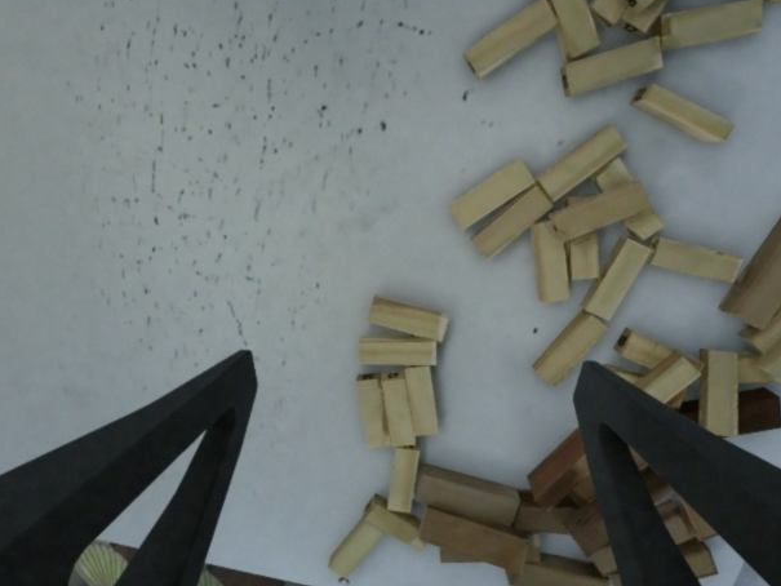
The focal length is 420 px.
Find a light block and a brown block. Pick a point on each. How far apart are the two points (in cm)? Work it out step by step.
Light block: at (488, 53), depth ≈ 23.2 cm
Brown block: at (500, 544), depth ≈ 27.9 cm
Offset in the image plane ≈ 30.7 cm
Depth offset = 27.9 - 23.2 = 4.7 cm
Total distance = √(offset in the image plane² + depth offset²) = √(30.7² + 4.7²) = 31.1 cm
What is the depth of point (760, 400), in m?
0.260
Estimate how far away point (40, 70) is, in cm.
25.9
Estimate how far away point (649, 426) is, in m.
0.078
